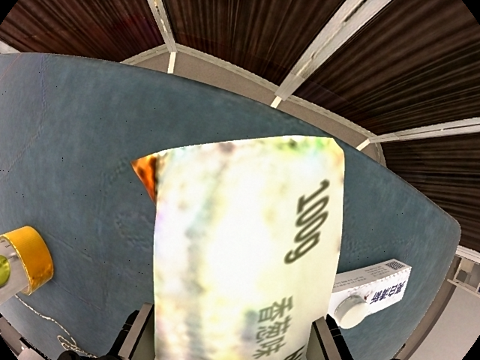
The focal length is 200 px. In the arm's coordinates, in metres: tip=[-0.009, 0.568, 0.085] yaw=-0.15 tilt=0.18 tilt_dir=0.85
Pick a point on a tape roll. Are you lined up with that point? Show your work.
Tape roll: pixel (37, 268)
Going straight down, the gripper lands at: (225, 243)
Gap right in the picture ≈ -0.255 m
Gap up in the picture ≈ -0.047 m
Picture right, in the arm's axes = (cos(yaw), sin(yaw)) = (cos(-0.15), sin(-0.15)) = (0.989, -0.149)
Picture up, in the arm's axes = (-sin(yaw), cos(yaw)) = (0.149, 0.989)
Move = gap right * picture right + gap up * picture up = -0.255 * (0.989, -0.149) + (-0.047) * (0.149, 0.989) = (-0.259, -0.008) m
Goal = tip + move = (-0.009, 0.568) + (-0.259, -0.008) = (-0.268, 0.560) m
Distance to move = sqrt((-0.259)^2 + (-0.008)^2) = 0.259 m
Lined up (within 0.02 m)? 0.259 >= 0.02, so no
